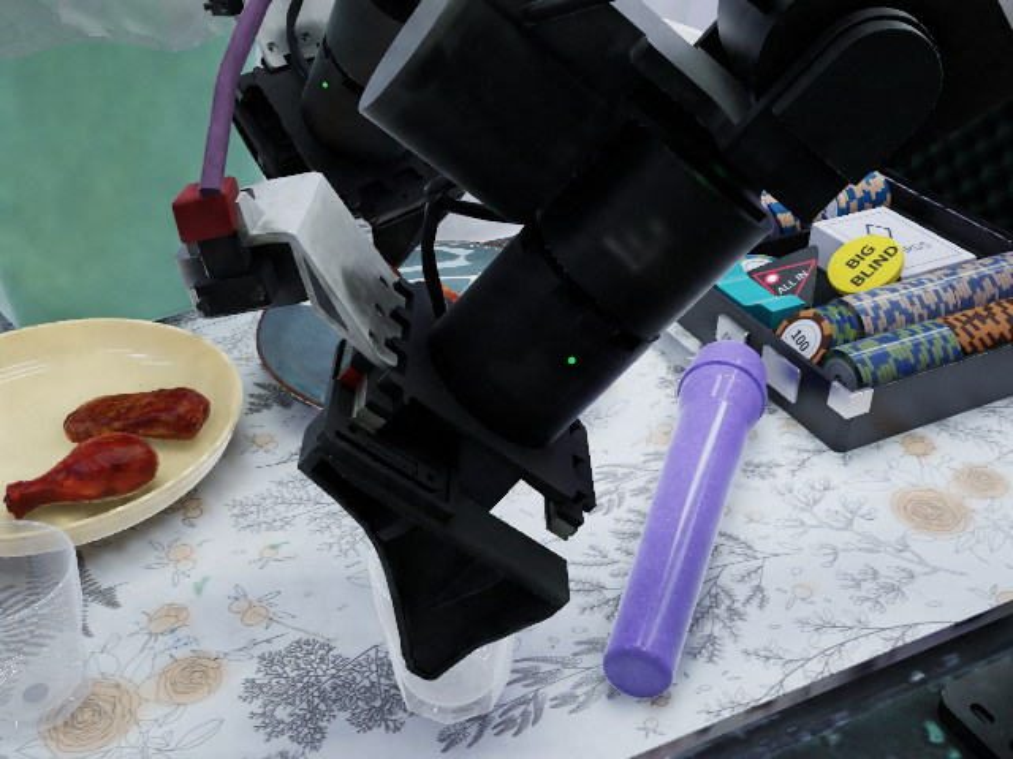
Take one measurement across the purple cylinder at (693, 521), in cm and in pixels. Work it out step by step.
True size ≈ 3.3 cm
Endpoints: (650, 507), (718, 530)
Size in the image = √((718 − 650)² + (530 − 507)²) = 72 px
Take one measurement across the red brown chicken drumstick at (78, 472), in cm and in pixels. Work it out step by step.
True size ≈ 2.8 cm
Endpoints: (72, 450), (87, 502)
Size in the image = √((87 − 72)² + (502 − 450)²) = 54 px
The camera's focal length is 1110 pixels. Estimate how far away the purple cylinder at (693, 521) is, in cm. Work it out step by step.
Distance from the camera = focal length × true size ÷ size in the image = 1110 × 3.3 ÷ 72 = 50.9 cm
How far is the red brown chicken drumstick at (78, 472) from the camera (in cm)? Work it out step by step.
Distance from the camera = focal length × true size ÷ size in the image = 1110 × 2.8 ÷ 54 = 57.6 cm
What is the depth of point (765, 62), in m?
0.289
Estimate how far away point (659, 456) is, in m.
0.602
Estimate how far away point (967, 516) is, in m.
0.559
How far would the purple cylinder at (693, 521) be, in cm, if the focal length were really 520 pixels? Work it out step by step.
Distance from the camera = focal length × true size ÷ size in the image = 520 × 3.3 ÷ 72 = 23.8 cm
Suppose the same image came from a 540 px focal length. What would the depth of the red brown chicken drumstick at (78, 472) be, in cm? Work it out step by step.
Distance from the camera = focal length × true size ÷ size in the image = 540 × 2.8 ÷ 54 = 28.0 cm
